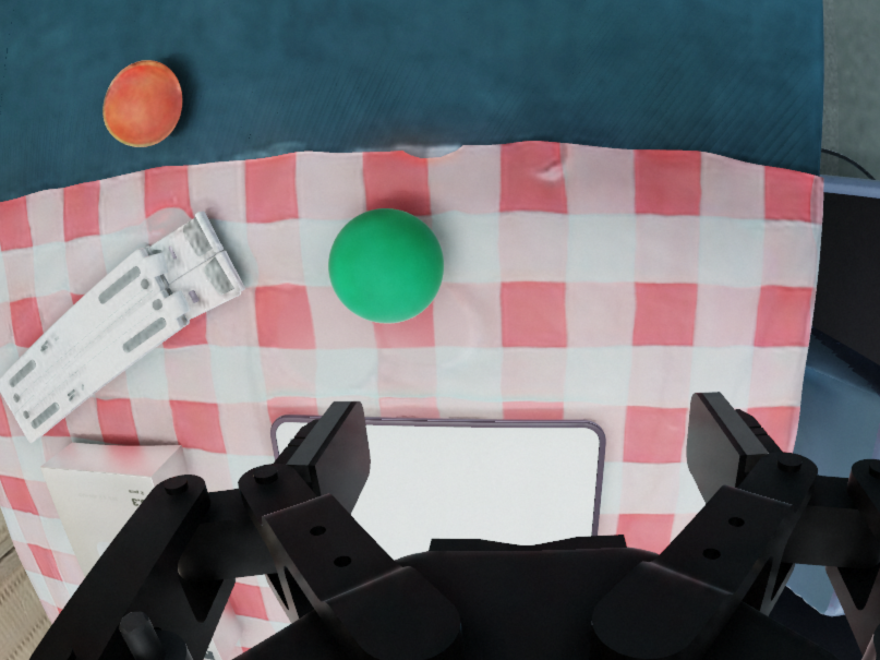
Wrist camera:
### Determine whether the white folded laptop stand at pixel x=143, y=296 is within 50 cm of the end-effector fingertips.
Yes.

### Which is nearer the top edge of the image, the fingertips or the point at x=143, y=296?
The point at x=143, y=296.

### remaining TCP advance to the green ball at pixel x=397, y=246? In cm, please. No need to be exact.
14 cm.

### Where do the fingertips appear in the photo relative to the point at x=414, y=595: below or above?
Above.

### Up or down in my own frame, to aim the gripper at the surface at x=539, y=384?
Down.

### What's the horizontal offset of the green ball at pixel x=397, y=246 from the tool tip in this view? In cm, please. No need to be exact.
6 cm left.

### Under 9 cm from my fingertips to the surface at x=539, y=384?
No.

